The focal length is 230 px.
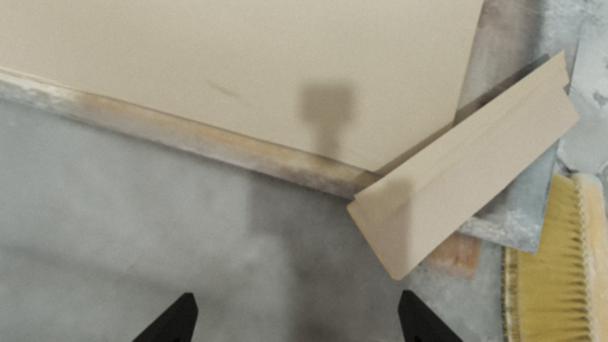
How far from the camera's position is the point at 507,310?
0.24 metres

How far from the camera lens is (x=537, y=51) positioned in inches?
8.87

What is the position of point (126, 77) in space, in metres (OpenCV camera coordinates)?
(-0.152, -0.079, 0.196)

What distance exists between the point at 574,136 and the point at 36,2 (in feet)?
1.80

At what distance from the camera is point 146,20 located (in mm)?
200

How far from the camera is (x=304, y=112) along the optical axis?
19.8 centimetres

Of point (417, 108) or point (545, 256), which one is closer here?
point (417, 108)

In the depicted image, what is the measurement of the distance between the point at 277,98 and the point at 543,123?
24.3cm

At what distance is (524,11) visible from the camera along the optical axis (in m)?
0.23

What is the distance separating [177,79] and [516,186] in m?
0.32

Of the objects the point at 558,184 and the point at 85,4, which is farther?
the point at 558,184

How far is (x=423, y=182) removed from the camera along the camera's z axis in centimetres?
18.4

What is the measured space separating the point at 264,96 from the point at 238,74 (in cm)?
3.0

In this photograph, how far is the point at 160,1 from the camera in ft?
0.66

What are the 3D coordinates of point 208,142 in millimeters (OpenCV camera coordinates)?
(-85, -26, 205)

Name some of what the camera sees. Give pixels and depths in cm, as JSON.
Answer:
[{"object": "long cream slab", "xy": [3, 70], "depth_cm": 19.8}]

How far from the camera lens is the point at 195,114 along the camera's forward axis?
7.70 inches
